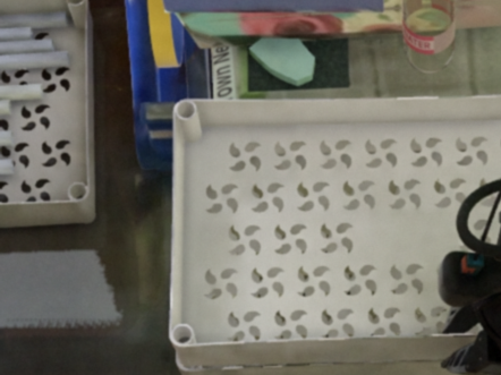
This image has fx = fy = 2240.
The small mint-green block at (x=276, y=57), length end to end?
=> 0.05 m
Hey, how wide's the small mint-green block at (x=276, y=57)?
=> 0.04 m
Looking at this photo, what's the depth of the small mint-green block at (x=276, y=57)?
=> 1.81 m
